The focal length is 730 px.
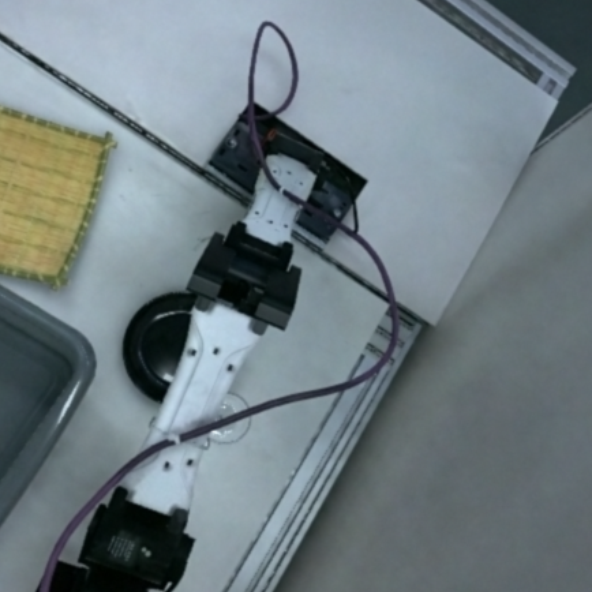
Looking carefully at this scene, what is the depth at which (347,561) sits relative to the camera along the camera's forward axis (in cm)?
79.9

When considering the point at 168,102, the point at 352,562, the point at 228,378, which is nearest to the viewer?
the point at 228,378

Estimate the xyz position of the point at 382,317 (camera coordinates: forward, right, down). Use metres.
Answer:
(1.047, 0.126, 0.031)

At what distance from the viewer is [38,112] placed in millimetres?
1011

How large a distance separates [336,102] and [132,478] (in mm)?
673

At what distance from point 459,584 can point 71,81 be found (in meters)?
0.83

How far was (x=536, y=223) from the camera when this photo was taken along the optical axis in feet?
2.93

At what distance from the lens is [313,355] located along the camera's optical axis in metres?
1.02

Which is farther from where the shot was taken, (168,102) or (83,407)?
(168,102)

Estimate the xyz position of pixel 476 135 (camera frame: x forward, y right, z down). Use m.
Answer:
(1.118, 0.282, -0.250)

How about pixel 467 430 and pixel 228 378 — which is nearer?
pixel 228 378

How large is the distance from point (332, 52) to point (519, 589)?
85.2 cm

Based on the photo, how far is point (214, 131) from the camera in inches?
40.98

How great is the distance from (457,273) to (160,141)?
0.47 m

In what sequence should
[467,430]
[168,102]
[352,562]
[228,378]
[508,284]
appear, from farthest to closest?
[168,102] → [508,284] → [352,562] → [467,430] → [228,378]

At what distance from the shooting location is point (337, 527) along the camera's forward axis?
0.91 metres

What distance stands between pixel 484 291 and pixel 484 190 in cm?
24.2

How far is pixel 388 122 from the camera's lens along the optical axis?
1.09 metres

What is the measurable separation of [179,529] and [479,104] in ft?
2.67

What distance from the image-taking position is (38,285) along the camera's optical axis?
3.183 feet

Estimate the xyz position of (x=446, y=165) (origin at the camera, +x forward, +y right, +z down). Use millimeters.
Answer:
(1098, 230, -199)

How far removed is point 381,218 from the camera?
1.06 metres

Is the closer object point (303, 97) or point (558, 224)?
point (558, 224)
